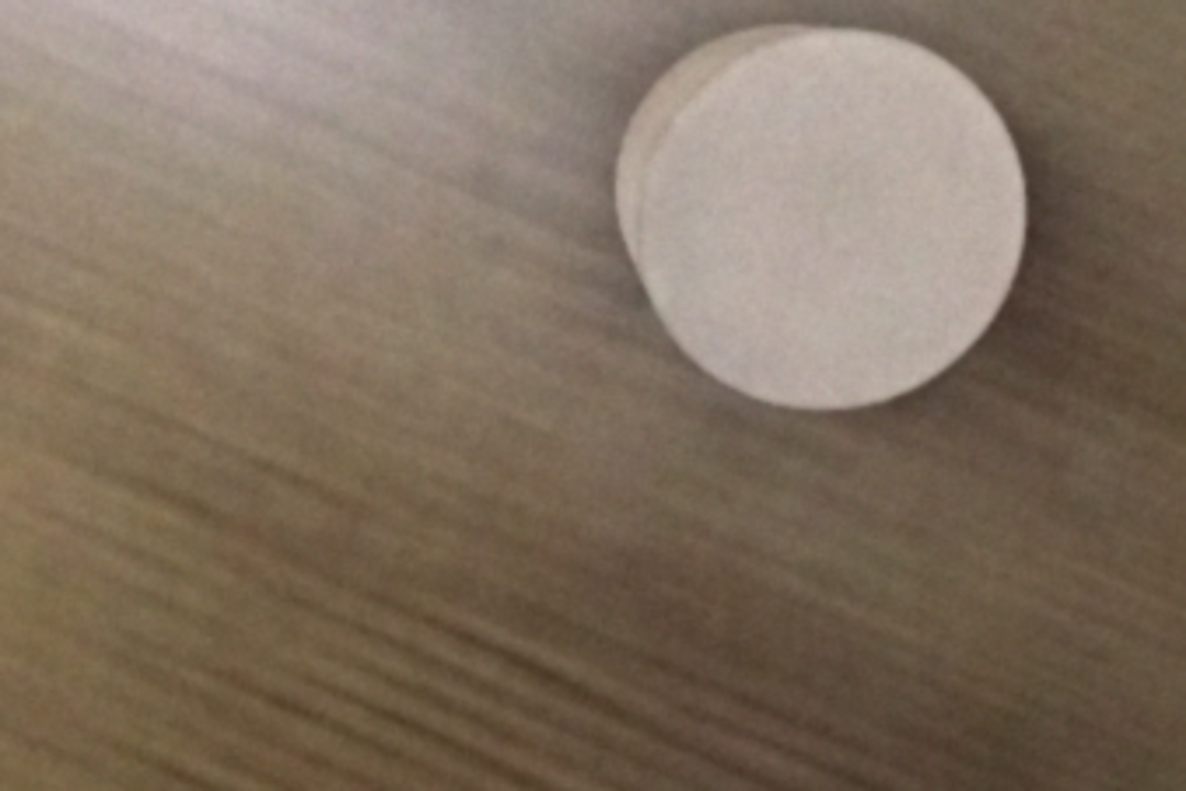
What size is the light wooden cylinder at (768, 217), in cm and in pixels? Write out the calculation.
True size ≈ 3.1 cm
Edges: (619, 217), (1024, 217)
Apparent size = 1024 − 619 = 405 px
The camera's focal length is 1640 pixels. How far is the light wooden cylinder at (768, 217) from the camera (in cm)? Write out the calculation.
Depth = focal length × true size ÷ apparent size = 1640 × 3.1 ÷ 405 = 12.6 cm
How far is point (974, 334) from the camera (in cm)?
12.5
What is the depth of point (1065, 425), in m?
0.157
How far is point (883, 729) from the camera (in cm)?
16.5
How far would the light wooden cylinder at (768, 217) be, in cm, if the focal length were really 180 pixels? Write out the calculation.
Depth = focal length × true size ÷ apparent size = 180 × 3.1 ÷ 405 = 1.4 cm
